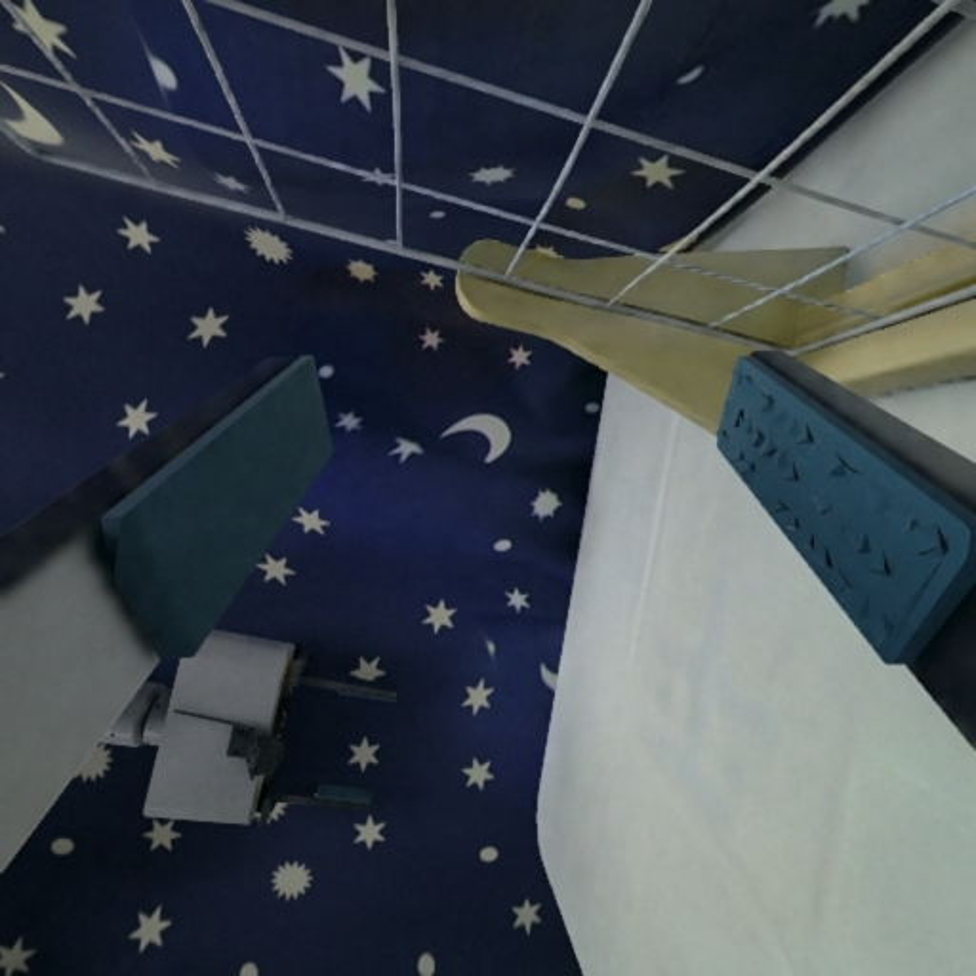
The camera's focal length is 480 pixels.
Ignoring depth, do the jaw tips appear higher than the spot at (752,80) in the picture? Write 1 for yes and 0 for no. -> 0
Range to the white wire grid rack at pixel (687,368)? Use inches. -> 9 inches
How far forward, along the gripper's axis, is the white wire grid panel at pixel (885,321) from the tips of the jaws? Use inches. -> 5 inches
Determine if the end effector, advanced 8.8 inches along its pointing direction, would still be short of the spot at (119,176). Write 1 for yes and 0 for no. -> 0
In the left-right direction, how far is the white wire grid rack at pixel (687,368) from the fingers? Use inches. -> right by 3 inches
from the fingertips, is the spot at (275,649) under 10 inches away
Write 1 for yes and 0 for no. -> 0
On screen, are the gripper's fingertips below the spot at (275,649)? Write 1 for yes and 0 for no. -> 0
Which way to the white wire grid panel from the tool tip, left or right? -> right
